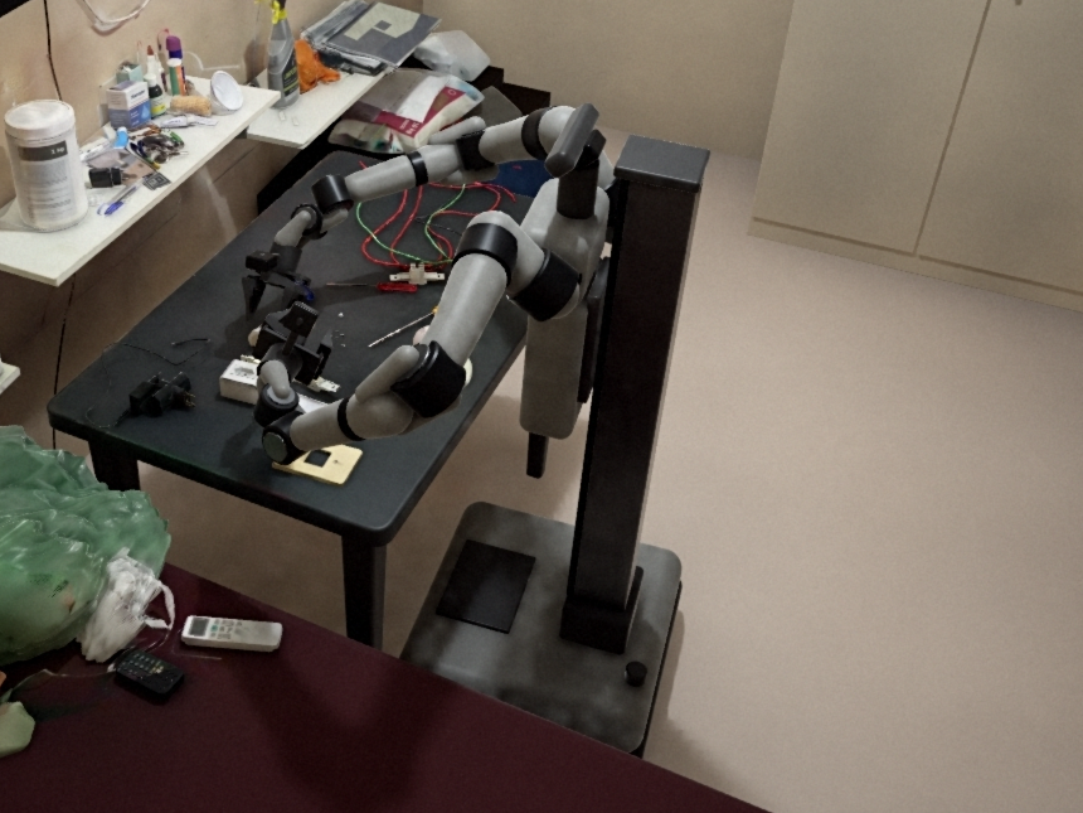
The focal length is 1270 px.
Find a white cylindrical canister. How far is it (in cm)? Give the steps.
Position in the image: (56, 197)
Edges: (13, 181), (81, 171)
Apparent size = √((81 - 13)² + (181 - 171)²) = 69 px
True size ≈ 12.1 cm
Distance from the camera = focal length · true size / apparent size = 1270 · 12.1 / 69 = 222.7 cm
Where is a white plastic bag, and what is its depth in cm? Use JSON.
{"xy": [121, 599], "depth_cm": 186.1}
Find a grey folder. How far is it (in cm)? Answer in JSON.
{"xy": [373, 30], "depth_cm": 356.8}
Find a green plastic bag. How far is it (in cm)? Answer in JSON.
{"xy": [24, 594], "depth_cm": 179.3}
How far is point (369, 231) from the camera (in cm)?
255.6
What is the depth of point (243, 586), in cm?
271.6
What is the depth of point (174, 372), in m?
2.184
